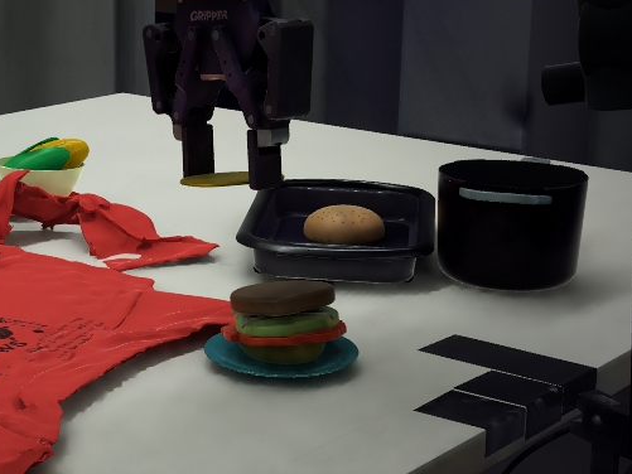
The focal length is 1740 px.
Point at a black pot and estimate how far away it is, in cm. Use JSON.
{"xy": [525, 219], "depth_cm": 129.7}
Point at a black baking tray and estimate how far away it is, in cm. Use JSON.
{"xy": [283, 255], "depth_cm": 132.8}
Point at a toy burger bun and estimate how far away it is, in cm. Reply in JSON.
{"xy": [348, 221], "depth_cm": 144.0}
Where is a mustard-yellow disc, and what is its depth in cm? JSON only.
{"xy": [206, 183], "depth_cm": 107.4}
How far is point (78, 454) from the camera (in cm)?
97.5
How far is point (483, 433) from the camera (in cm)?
102.6
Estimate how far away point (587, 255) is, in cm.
143.4
